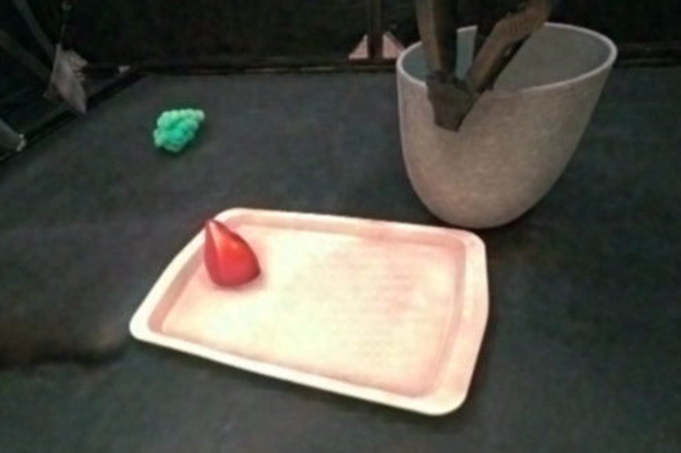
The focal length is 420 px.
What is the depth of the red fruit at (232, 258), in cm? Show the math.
True size ≈ 4.2 cm
Opposite edges: (232, 229), (232, 287)
Size in the image = 287 − 229 = 58 px
Depth = focal length × true size ÷ size in the image = 420 × 4.2 ÷ 58 = 30.4 cm
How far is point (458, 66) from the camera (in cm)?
31.9
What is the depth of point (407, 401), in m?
0.211
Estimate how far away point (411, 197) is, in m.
0.354
